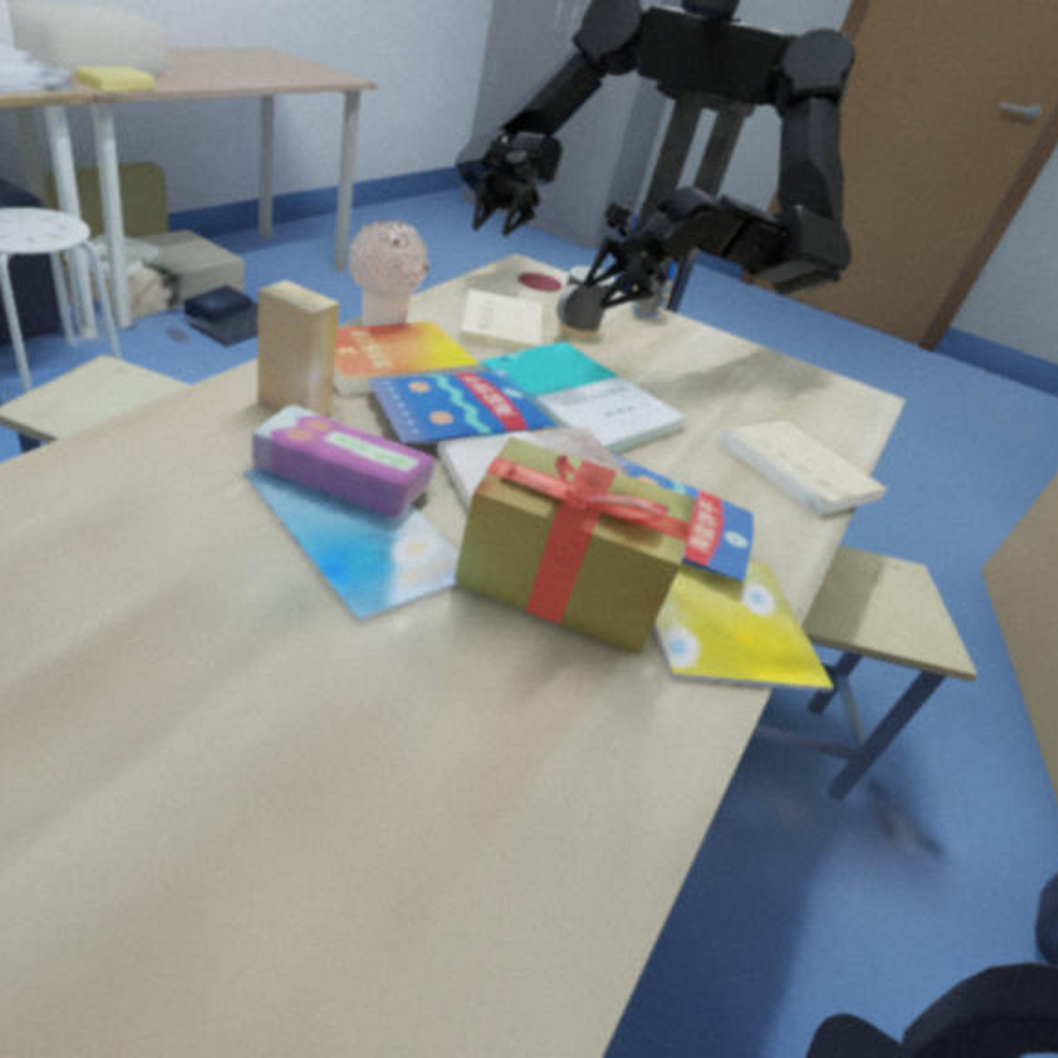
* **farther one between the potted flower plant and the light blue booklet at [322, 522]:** The potted flower plant
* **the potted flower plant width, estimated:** 11.8 cm
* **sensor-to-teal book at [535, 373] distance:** 121.2 cm
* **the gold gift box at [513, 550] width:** 20.5 cm
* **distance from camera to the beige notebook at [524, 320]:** 137.7 cm
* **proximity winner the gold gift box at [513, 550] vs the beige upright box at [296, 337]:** The gold gift box
